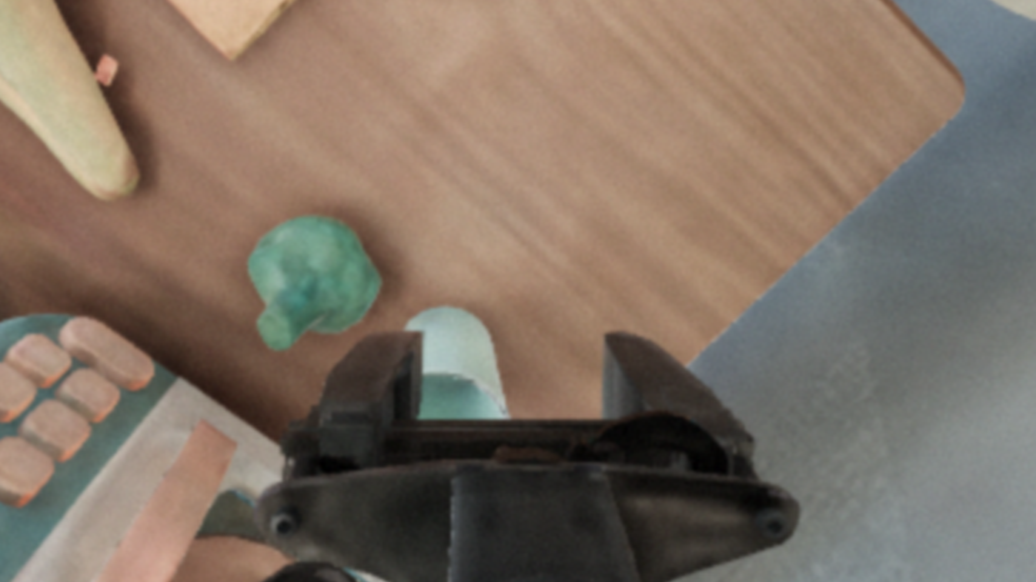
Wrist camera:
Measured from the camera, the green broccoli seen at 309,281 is 10 inches away.
